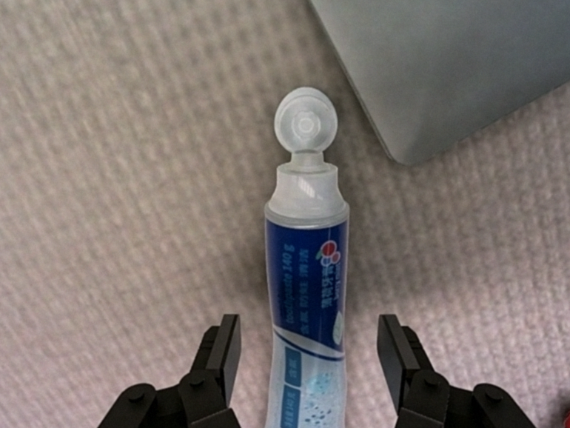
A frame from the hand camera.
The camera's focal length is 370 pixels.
nearer to lens (the point at column 339, row 387 / the toothpaste tube near column 292, row 278): The toothpaste tube near column 292, row 278
depth at the point at column 75, row 58: 0.17 metres
the point at column 327, row 336 depth value: 0.17 metres
